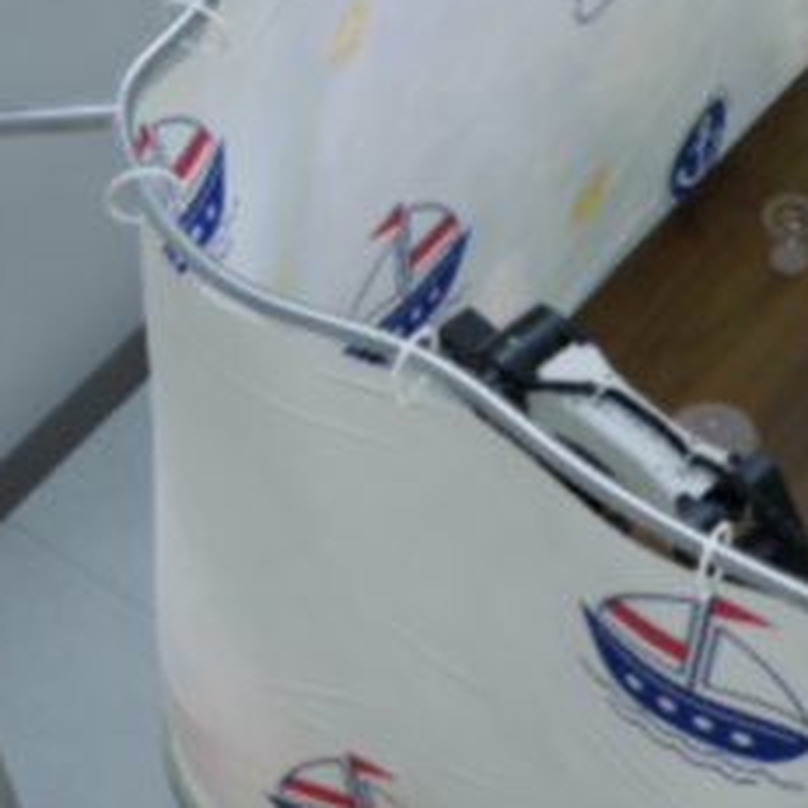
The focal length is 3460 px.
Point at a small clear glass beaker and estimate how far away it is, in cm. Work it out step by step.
Location: (792, 225)
Endpoints: (794, 195), (794, 271)
Size in the image = 271 - 195 = 76 px
Actual size: about 7.2 cm
Depth = focal length * actual size / size in the image = 3460 * 7.2 / 76 = 327.8 cm
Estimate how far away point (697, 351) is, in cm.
323.4
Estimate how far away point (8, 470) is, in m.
3.993
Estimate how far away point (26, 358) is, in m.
3.926
